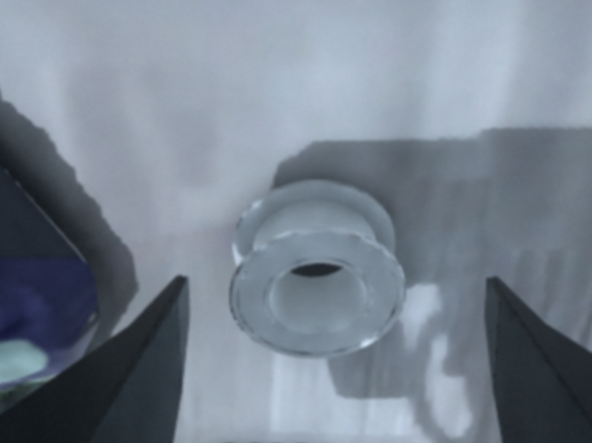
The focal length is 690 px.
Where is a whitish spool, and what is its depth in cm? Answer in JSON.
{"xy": [329, 231], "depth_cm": 16.9}
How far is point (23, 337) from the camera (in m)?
0.174
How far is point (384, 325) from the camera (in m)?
0.189
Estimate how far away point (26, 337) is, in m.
0.174
